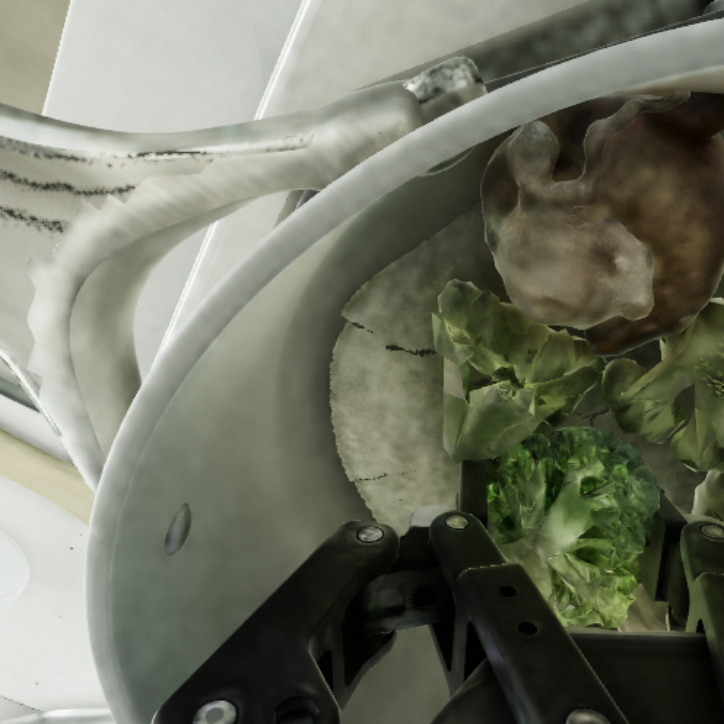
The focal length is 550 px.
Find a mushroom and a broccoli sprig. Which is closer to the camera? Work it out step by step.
Mushroom: at (626, 240), depth ≈ 11.8 cm
Broccoli sprig: at (561, 380), depth ≈ 15.2 cm
Comparison: 11.8 < 15.2
Closer: mushroom
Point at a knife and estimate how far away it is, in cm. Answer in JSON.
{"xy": [69, 720], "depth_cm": 32.7}
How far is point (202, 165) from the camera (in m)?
0.07
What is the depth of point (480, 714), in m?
0.08
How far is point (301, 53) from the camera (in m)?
0.18
